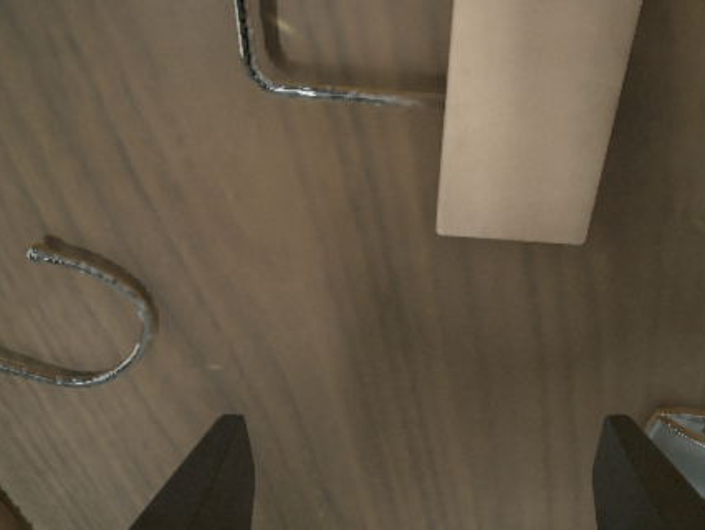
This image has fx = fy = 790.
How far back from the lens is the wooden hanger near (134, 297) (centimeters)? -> About 17.8cm.
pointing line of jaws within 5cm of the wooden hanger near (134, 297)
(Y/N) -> N
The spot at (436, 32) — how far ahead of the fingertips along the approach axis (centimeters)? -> That'd be 6.8cm.
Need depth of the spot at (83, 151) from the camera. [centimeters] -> The spot at (83, 151) sits about 15.9cm away.
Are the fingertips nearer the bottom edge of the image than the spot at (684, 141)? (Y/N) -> Y.
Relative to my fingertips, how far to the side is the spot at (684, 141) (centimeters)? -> 5.3cm right, more or less.
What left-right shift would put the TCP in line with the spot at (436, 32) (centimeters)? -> That's 0.3cm right.
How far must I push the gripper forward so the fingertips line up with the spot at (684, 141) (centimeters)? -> Around 6.8cm to go.
